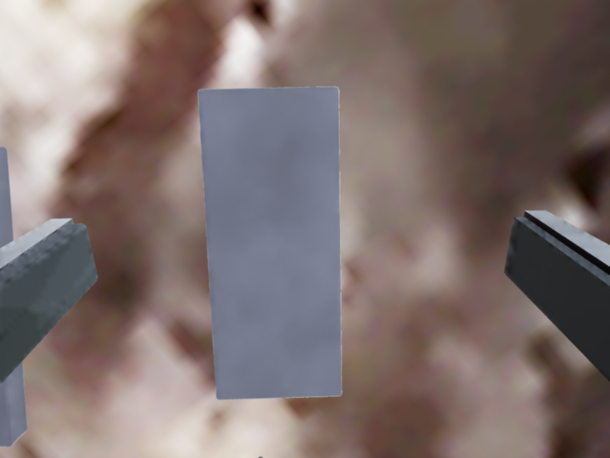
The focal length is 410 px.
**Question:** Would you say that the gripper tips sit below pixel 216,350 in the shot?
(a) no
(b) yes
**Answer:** (a)

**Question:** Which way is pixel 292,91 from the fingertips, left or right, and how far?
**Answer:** Left 0.002 m.

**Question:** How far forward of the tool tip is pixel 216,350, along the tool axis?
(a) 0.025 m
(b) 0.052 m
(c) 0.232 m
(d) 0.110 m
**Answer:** (a)

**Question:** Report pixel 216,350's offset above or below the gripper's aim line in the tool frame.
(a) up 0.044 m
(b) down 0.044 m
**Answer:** (b)

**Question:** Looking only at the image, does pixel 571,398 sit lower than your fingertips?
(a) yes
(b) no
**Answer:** (a)

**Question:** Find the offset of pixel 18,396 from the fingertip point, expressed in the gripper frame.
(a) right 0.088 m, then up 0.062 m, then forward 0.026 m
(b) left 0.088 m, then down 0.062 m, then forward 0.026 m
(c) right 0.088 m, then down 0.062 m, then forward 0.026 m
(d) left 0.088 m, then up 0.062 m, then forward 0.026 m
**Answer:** (b)

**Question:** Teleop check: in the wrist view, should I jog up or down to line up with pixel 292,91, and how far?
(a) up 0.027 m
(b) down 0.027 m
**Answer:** (a)

